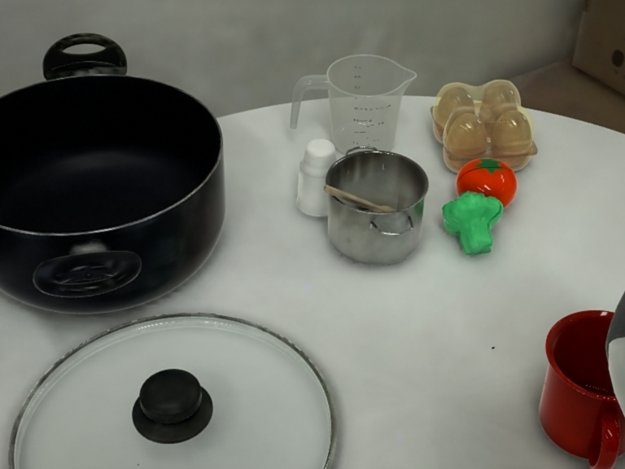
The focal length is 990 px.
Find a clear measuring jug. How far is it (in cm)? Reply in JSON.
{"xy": [357, 98], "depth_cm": 99.6}
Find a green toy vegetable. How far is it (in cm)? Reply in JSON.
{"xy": [460, 214], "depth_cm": 92.6}
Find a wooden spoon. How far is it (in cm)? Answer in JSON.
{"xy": [358, 201], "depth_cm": 90.7}
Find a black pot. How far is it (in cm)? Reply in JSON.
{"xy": [147, 170], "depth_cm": 101.4}
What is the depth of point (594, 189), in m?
1.029
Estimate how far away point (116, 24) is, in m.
1.160
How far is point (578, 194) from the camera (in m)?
1.022
